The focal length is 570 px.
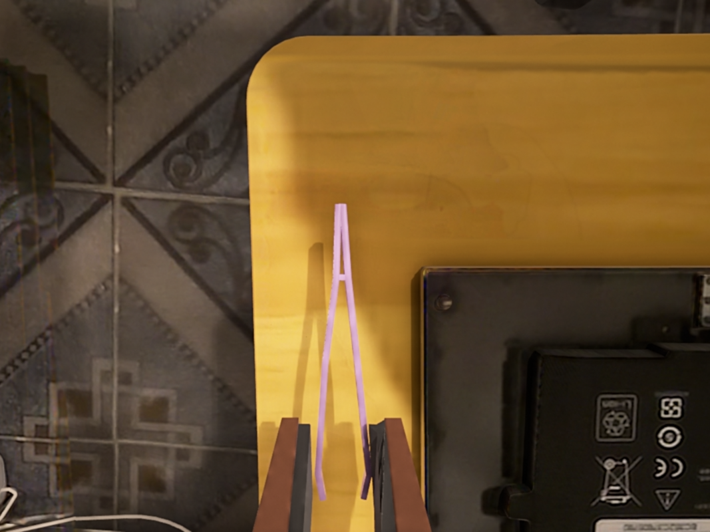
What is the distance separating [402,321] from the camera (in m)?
0.187

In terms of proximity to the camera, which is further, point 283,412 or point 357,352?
point 283,412

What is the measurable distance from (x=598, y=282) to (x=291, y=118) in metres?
0.110

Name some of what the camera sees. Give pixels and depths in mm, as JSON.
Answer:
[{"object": "purple tweezers", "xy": [339, 220], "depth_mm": 145}]

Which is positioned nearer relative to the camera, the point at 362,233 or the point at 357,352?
the point at 357,352

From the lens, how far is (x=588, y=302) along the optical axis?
0.585 feet

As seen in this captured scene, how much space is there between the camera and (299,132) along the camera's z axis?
181 mm

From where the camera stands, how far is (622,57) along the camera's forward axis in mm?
181

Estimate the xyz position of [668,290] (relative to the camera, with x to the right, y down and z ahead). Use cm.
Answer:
(9.8, 0.8, 17.9)

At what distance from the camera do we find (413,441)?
0.191 m

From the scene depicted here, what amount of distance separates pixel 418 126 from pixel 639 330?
9.5 centimetres

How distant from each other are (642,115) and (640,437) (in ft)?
0.329

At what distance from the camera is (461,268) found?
174 mm

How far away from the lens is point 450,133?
182 mm

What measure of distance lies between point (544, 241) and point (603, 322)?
3.1 cm

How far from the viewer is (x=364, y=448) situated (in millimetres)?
145

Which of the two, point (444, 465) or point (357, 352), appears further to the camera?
point (444, 465)

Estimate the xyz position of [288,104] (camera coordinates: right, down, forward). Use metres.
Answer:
(-0.021, -0.052, 0.180)
